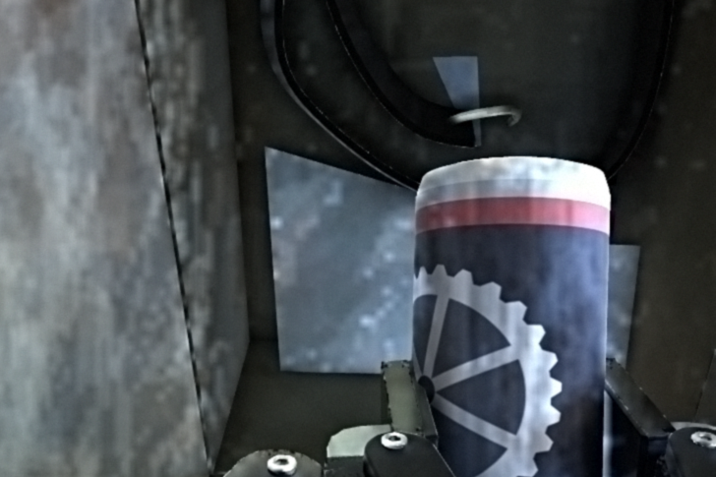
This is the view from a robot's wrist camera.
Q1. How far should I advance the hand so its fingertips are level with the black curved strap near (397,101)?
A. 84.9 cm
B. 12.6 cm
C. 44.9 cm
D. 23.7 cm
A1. D

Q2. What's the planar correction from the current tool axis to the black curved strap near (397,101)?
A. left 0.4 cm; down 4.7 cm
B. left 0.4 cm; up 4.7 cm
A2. B

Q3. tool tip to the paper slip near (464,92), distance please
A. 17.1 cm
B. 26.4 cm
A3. B

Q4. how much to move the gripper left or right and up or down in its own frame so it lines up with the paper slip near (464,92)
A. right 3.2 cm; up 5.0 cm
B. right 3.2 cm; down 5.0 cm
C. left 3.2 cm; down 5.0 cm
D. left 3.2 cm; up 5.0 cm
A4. A

